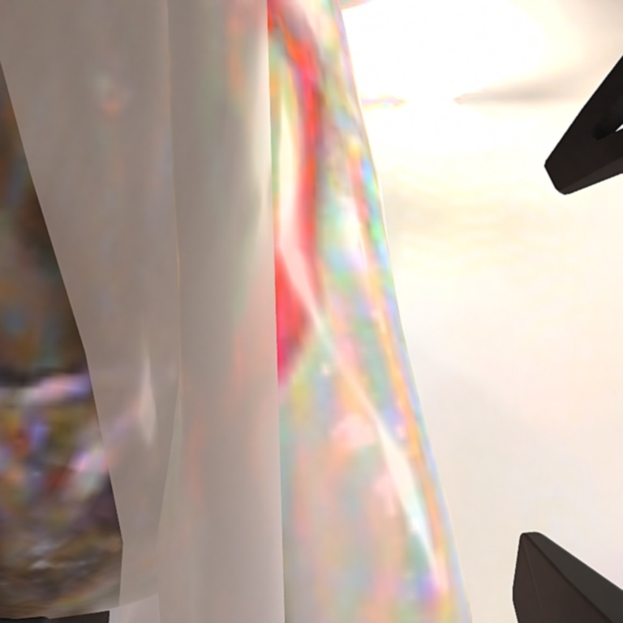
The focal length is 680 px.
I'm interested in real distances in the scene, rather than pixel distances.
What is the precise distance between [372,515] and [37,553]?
0.036m

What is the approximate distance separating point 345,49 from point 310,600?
6.1cm

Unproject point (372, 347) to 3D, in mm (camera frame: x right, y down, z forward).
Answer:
(7, 4, 73)

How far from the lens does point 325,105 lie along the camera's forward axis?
0.078m

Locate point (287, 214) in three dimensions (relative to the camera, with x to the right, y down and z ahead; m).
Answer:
(-0.003, -0.010, 0.072)

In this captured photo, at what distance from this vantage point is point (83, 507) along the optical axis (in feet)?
0.237

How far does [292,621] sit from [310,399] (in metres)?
0.022

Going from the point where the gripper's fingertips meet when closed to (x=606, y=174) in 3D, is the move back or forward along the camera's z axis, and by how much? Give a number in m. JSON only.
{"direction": "forward", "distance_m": 0.064}

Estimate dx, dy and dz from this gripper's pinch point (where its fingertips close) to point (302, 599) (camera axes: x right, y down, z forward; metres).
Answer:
(-0.001, -0.013, -0.041)

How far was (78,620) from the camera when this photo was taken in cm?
9.4

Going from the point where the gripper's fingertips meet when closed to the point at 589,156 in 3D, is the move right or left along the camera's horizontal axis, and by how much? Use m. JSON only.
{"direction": "right", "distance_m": 0.072}

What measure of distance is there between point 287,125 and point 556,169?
134 millimetres

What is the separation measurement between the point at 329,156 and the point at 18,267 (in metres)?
0.037

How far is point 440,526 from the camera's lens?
67 millimetres

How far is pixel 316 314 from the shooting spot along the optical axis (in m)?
0.072

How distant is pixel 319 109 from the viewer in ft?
0.253

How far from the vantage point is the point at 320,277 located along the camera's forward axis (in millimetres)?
74

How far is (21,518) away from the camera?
0.071m

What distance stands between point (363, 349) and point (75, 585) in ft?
0.135

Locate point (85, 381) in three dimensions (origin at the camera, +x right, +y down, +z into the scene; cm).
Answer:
(-2.5, 0.8, 7.4)

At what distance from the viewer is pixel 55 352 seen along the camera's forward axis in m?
0.075

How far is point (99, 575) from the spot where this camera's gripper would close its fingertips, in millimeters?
42
